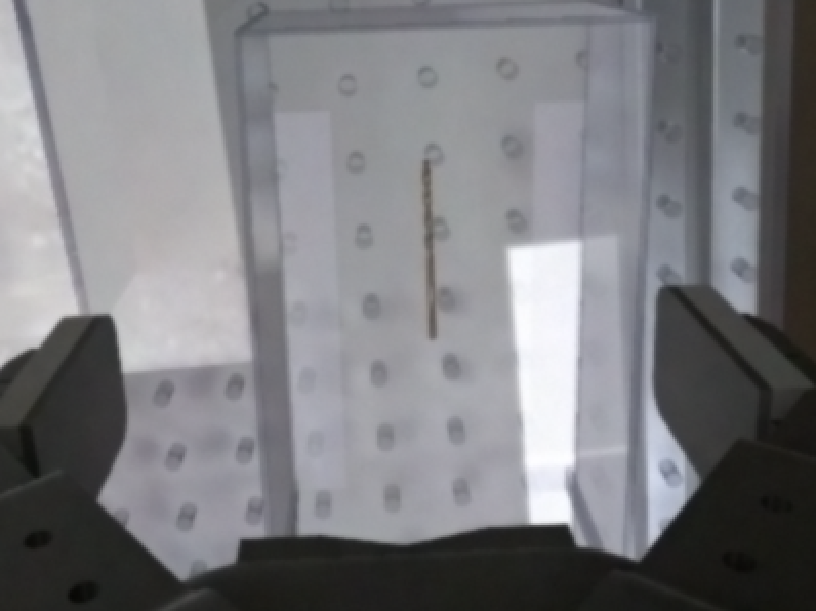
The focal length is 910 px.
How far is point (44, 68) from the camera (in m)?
0.227
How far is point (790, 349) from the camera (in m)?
0.124
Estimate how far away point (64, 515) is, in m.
0.079
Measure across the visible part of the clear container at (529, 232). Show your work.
Real size ≈ 10.4 cm
Edge pixels: (246, 260), (645, 280)
Apparent size = √((645 − 246)² + (280 − 260)²) = 400 px
